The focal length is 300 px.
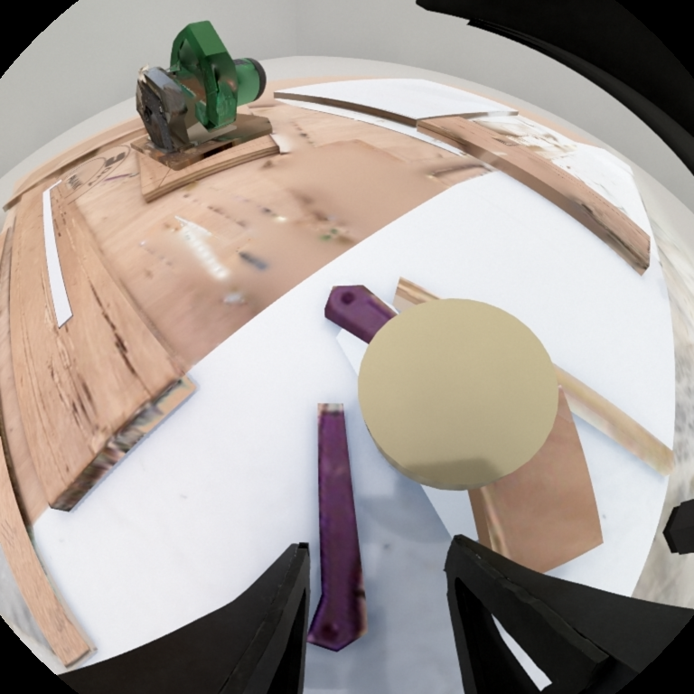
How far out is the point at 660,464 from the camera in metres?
0.134

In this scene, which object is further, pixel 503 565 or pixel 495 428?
pixel 495 428

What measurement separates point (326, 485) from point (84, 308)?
0.228m

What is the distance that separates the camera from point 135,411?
0.140 meters

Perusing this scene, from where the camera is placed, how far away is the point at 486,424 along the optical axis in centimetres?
11.9

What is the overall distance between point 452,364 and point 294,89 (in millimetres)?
851

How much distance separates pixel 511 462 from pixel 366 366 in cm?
8.2

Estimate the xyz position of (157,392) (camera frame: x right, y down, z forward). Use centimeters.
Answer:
(-10.8, 2.6, 14.7)

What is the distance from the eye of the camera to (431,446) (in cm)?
12.0

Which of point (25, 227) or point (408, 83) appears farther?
point (408, 83)

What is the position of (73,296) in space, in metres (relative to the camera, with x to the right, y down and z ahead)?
(-0.237, -0.044, 0.184)

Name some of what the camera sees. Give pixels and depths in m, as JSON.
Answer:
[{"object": "purple tapered bar", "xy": [336, 513], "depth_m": 0.130}, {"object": "wooden plank", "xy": [85, 387], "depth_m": 0.144}, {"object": "white panel", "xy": [426, 99], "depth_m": 0.579}, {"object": "beige disc", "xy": [426, 380], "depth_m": 0.137}, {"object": "green electric saw", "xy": [178, 123], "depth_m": 0.298}, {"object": "long wooden strip", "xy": [645, 442], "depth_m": 0.142}]

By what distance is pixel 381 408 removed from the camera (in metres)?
0.134

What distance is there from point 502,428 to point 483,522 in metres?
0.050

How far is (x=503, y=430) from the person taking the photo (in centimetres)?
11.6

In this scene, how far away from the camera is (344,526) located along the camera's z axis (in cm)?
12.7

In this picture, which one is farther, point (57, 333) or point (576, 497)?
point (57, 333)

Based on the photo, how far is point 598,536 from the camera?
0.100m
